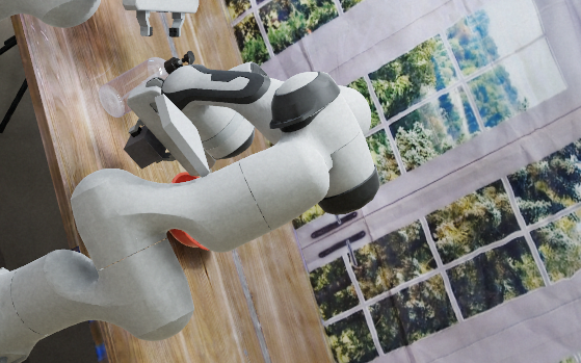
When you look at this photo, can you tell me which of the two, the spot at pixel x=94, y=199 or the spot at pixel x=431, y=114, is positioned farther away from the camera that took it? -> the spot at pixel x=431, y=114
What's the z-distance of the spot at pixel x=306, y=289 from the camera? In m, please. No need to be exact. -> about 2.9 meters
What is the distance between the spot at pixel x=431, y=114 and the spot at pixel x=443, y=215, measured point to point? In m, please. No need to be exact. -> about 0.2 meters
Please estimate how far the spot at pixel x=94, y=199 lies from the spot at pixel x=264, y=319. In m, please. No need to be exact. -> about 1.0 meters
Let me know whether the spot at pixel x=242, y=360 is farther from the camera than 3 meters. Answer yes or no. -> no
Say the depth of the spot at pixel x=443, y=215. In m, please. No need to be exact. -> about 2.8 meters
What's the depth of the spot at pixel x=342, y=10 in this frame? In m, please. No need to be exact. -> about 2.9 meters
